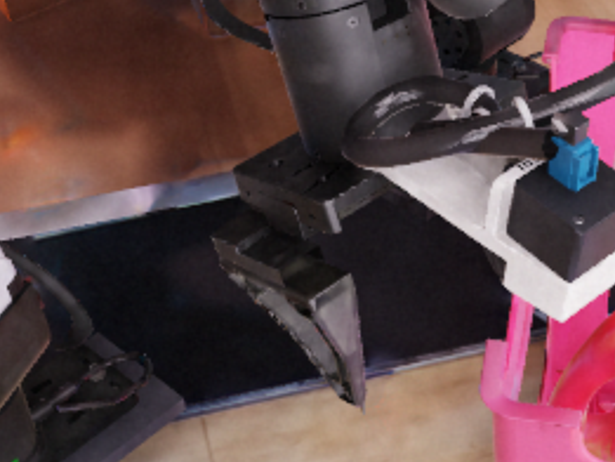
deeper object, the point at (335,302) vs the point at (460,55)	point at (460,55)
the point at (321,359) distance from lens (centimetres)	46
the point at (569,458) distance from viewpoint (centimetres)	53
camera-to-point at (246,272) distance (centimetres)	44
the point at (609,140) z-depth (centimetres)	78
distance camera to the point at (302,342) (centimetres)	47
